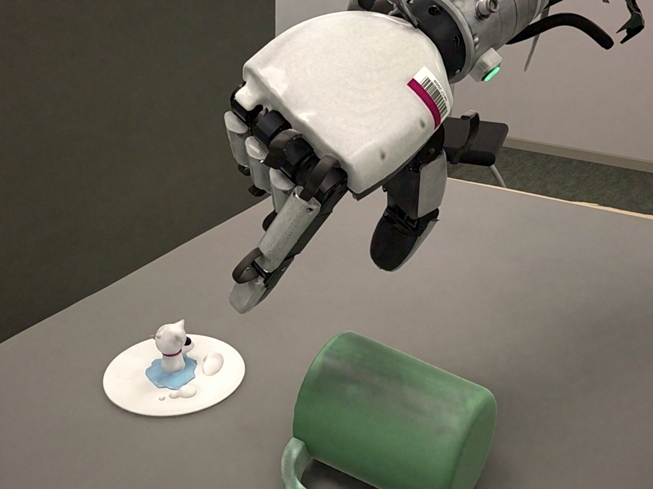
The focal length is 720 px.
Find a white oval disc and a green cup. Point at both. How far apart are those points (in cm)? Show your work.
White oval disc: pixel (200, 385), depth: about 54.2 cm
Green cup: pixel (419, 408), depth: about 41.0 cm
Difference across the image: about 14.8 cm
Depth difference = 54.2 - 41.0 = 13.2 cm
Total distance = sqrt(difference across the image^2 + depth difference^2) = sqrt(14.8^2 + 13.2^2) = 19.8 cm
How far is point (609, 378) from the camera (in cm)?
57.3
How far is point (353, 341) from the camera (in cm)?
45.6
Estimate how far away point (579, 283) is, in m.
0.721
